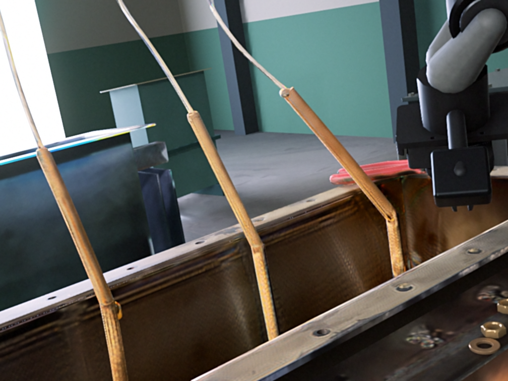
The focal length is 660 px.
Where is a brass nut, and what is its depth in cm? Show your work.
Location: (491, 328)
Opposite edges: (481, 329), (505, 329)
Apparent size = 505 - 481 = 24 px
Physical size ≈ 1.9 cm
Distance from the camera = focal length · physical size / apparent size = 660 · 1.9 / 24 = 52.2 cm
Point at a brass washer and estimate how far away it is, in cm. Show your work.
Location: (492, 342)
Opposite edges: (469, 346), (499, 346)
Apparent size = 499 - 469 = 30 px
Physical size ≈ 2.3 cm
Distance from the camera = focal length · physical size / apparent size = 660 · 2.3 / 30 = 50.6 cm
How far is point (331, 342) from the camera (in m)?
0.46
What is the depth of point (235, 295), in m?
0.81
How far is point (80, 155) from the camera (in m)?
1.70
